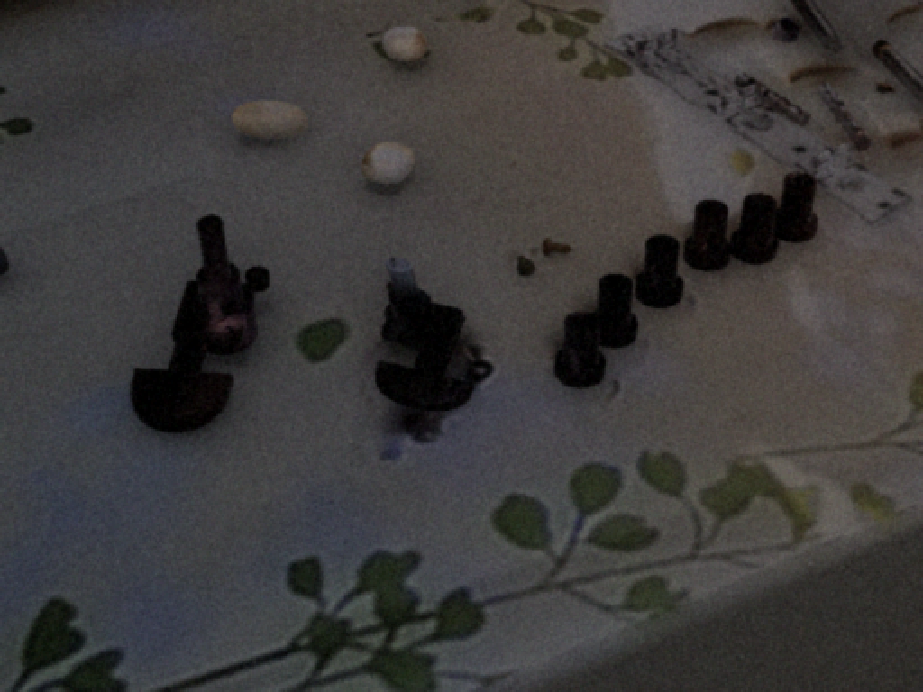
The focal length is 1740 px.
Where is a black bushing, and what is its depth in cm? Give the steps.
Pixel: (761, 238)
Edges: (754, 193), (754, 264)
Size in the image = 264 - 193 = 71 px
Physical size ≈ 1.7 cm
Distance from the camera = focal length × physical size / size in the image = 1740 × 1.7 / 71 = 41.7 cm
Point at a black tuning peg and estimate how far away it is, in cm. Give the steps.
Pixel: (195, 404)
Edges: (161, 432), (234, 263)
Size in the image = √((234 - 161)² + (432 - 263)²) = 184 px
Physical size ≈ 4.1 cm
Distance from the camera = focal length × physical size / size in the image = 1740 × 4.1 / 184 = 38.8 cm
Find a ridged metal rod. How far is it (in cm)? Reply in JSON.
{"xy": [848, 125], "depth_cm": 44.7}
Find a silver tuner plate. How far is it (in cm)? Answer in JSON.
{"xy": [821, 164], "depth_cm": 43.2}
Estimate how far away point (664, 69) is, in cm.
47.2
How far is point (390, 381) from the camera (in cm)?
37.6
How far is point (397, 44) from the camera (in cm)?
47.1
